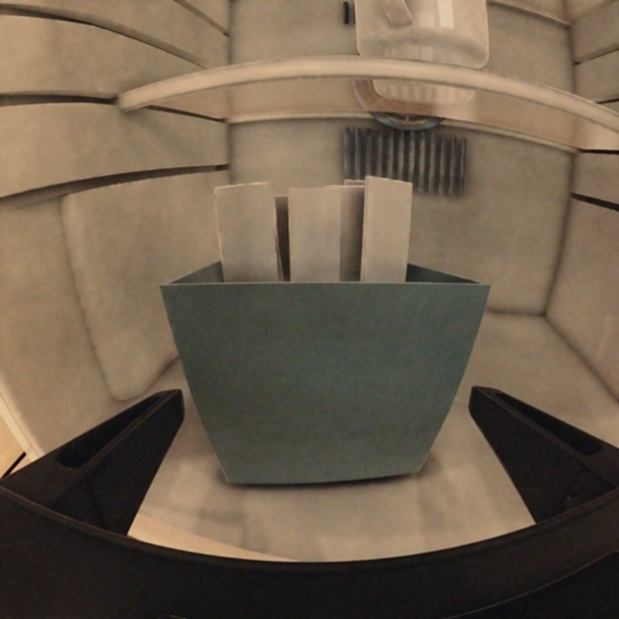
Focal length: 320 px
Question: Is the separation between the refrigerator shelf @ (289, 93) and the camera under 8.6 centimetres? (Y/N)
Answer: N

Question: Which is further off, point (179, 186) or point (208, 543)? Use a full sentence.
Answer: From the camera's viewpoint, the farther of point (179, 186) and point (208, 543) is point (179, 186).

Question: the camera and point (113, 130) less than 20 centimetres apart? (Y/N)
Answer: Y

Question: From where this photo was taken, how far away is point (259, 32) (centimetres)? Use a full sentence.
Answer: Looking through the camera, point (259, 32) is about 18.5 centimetres away.

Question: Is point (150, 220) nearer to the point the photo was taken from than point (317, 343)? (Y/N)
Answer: N

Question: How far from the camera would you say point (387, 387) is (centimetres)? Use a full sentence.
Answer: Looking through the camera, point (387, 387) is about 8.5 centimetres away.

